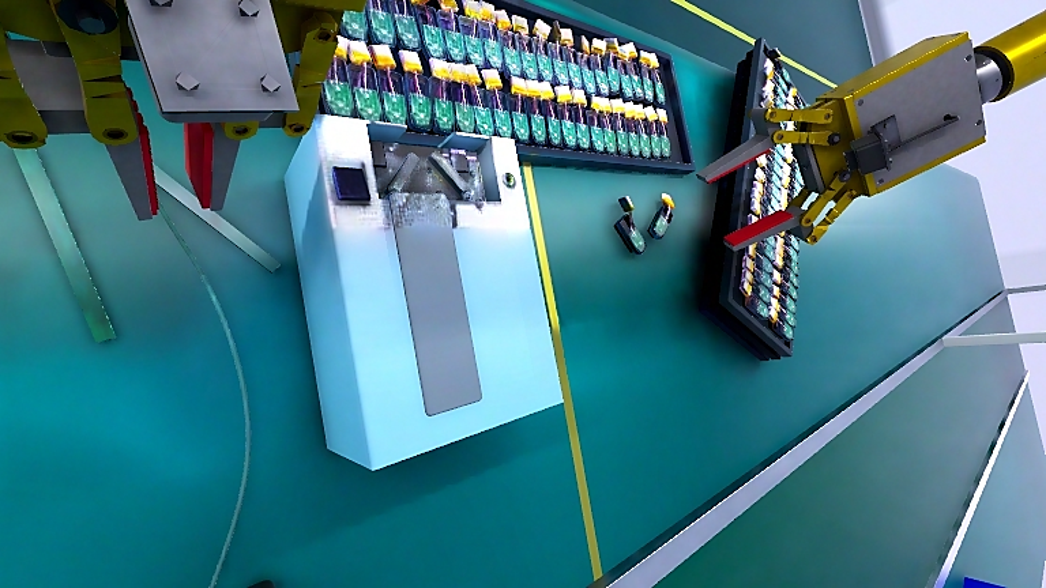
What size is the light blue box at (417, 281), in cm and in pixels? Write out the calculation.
Real size ≈ 18.6 cm
Endpoints: (388, 122), (448, 443)
Size in pixels = sqrt((448 - 388)^2 + (443 - 122)^2) = 327 px
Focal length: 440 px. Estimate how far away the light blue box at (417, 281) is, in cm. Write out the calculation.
Distance from the camera = focal length * real size / size in pixels = 440 * 18.6 / 327 = 25.0 cm
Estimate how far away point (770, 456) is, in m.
0.62
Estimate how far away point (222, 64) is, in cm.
9.7
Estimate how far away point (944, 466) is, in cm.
112.8
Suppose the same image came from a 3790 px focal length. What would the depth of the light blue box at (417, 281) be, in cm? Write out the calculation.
Distance from the camera = focal length * real size / size in pixels = 3790 * 18.6 / 327 = 215.6 cm
